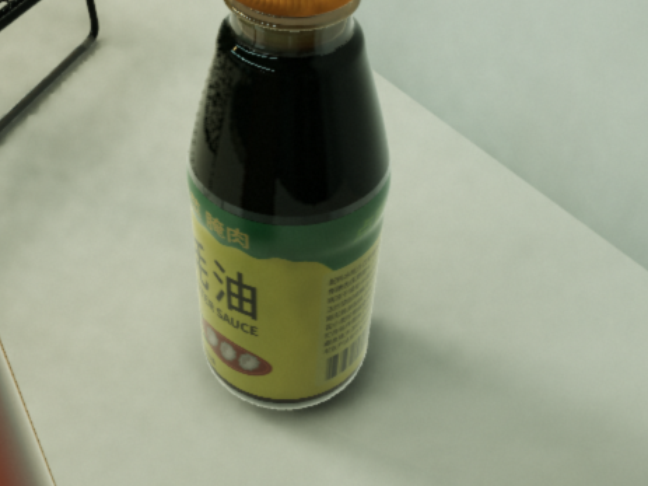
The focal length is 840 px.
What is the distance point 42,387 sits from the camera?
273 mm

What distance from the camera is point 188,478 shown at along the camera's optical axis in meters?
0.252

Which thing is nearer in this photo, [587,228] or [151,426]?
[151,426]

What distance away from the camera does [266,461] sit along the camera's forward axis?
25.7cm

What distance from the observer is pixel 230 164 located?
0.204 metres

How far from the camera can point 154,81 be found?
39.6 centimetres

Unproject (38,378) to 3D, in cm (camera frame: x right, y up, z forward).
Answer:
(-9.4, -4.5, 27.5)

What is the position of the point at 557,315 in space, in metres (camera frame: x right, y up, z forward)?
(0.084, -0.026, 0.304)

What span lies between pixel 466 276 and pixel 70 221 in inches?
6.07

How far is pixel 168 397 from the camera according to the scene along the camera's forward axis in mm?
272

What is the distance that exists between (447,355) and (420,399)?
22 mm

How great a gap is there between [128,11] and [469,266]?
0.235 metres

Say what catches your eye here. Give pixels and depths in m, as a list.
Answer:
- small dark seasoning bottle (287, 121): 0.195 m

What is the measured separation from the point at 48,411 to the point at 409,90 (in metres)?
0.221

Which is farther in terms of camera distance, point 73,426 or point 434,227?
point 434,227

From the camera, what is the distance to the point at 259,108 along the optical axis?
0.637 feet

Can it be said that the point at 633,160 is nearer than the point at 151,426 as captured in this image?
No

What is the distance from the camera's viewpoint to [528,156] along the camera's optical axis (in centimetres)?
35.0
